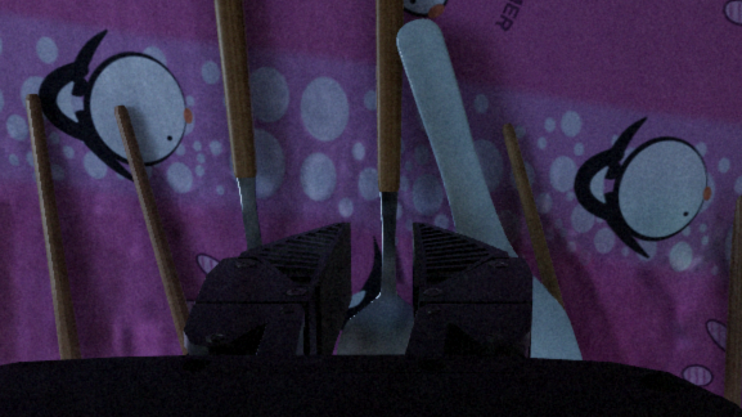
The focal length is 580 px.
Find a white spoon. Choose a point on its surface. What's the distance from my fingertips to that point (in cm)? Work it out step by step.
Where the fingertips would meet: at (381, 262), depth ≈ 19.7 cm
White spoon: at (421, 46), depth ≈ 20.4 cm
Ahead = object depth - fingertip depth = 20.4 - 19.7 = 0.7 cm
Right of the fingertips ≈ 1.3 cm
Down from the fingertips ≈ -7.5 cm
Distance = √(ahead² + right² + down²) = √(0.7² + 1.3² + (-7.5)²) = 7.6 cm
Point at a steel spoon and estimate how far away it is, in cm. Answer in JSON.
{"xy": [395, 327], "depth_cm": 23.1}
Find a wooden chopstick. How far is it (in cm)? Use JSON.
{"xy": [145, 202], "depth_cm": 21.5}
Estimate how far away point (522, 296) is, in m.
0.125
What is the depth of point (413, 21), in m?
0.204
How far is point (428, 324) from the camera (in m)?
0.108
